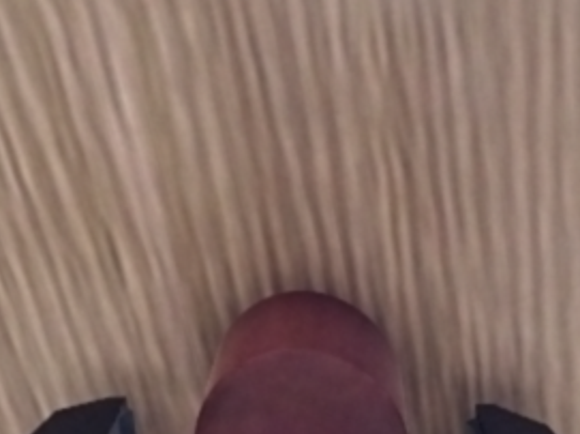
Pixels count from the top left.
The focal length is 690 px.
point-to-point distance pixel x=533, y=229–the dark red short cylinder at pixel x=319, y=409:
44 millimetres
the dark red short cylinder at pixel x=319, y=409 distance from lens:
106 millimetres
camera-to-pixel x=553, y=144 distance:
103 millimetres
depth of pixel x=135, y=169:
111 millimetres
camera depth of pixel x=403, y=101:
102 millimetres
